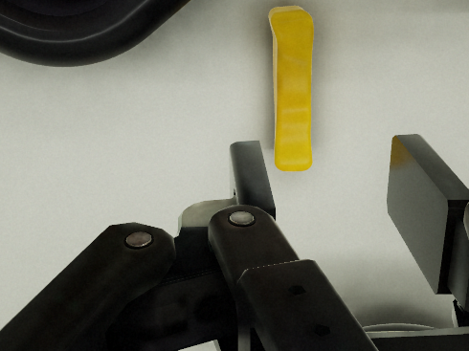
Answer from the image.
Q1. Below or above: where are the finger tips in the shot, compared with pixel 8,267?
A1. above

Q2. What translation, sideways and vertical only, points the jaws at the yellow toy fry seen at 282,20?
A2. 0.4 centimetres left / 2.8 centimetres up

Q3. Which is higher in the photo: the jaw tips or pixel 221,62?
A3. pixel 221,62

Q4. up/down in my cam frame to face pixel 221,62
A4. up

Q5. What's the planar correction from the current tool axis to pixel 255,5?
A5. 1.2 centimetres left / 3.1 centimetres up

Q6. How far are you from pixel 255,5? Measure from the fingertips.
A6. ~6.6 centimetres

